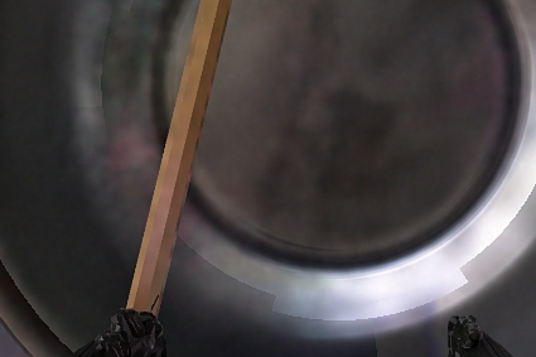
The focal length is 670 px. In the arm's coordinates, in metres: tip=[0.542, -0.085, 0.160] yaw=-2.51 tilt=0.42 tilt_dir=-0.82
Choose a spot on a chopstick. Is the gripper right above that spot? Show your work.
Chopstick: at (169, 218)
Where the gripper would land: (335, 218)
Error right in the picture ≈ -0.037 m
Error up in the picture ≈ 0.009 m
Picture right, in the arm's axes = (cos(yaw), sin(yaw)) = (cos(-2.51), sin(-2.51)) = (-0.807, -0.590)
Picture up, in the arm's axes = (-sin(yaw), cos(yaw)) = (0.590, -0.807)
Move = error right × picture right + error up × picture up = -0.037 × (-0.807, -0.590) + 0.009 × (0.590, -0.807) = (0.035, 0.015) m
New position = tip + move = (0.542, -0.085) + (0.035, 0.015) = (0.577, -0.070) m
Distance to move = √(0.035² + 0.015²) = 0.038 m
Lined up (within 0.02 m)? 0.038 ≥ 0.02, so no
